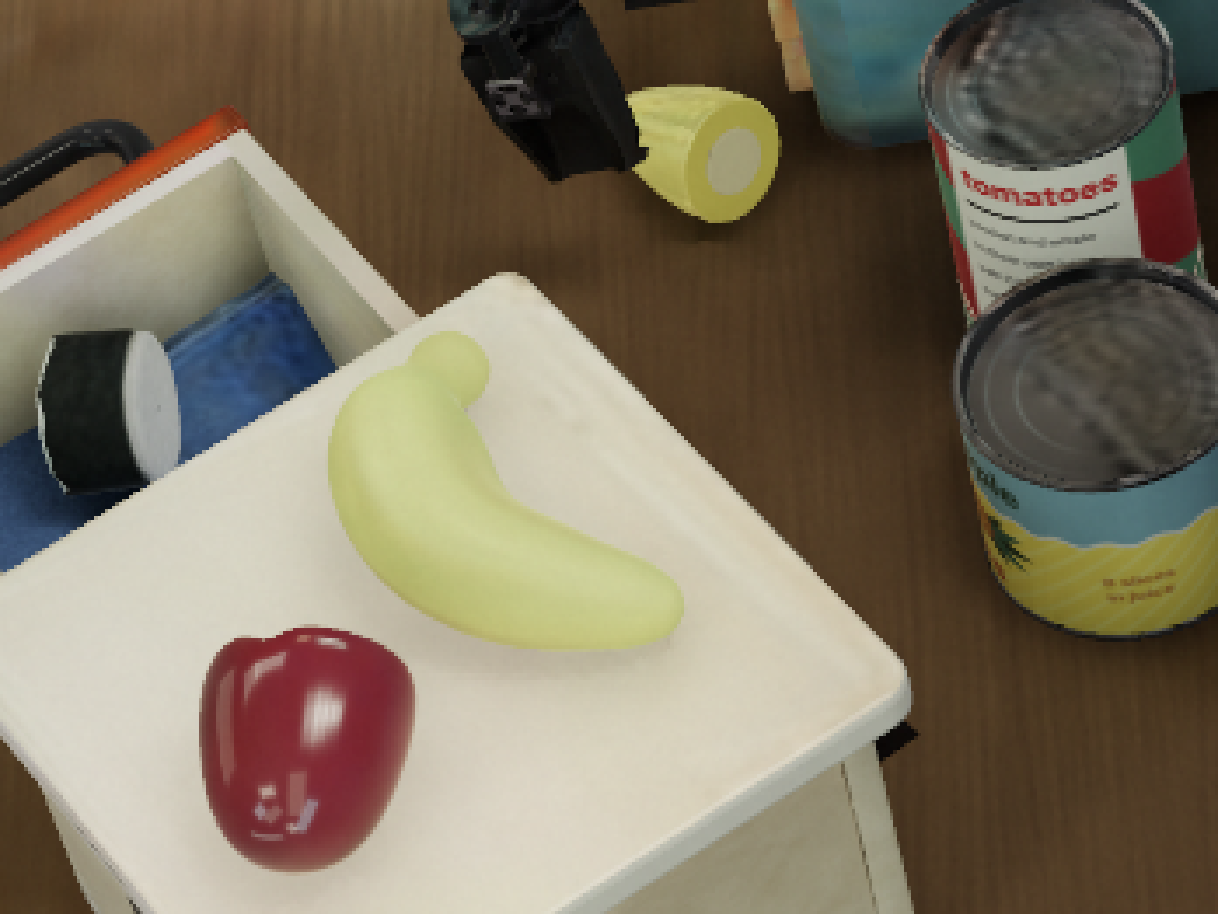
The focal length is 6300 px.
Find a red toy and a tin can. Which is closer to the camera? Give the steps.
Red toy: at (301, 804), depth: about 122.4 cm
Tin can: at (1101, 549), depth: about 136.0 cm
Depths: 122.4 < 136.0
Answer: red toy
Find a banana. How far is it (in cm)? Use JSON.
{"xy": [493, 545], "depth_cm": 126.0}
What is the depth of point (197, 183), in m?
1.41
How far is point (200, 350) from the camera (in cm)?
142.3
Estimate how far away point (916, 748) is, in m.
1.37
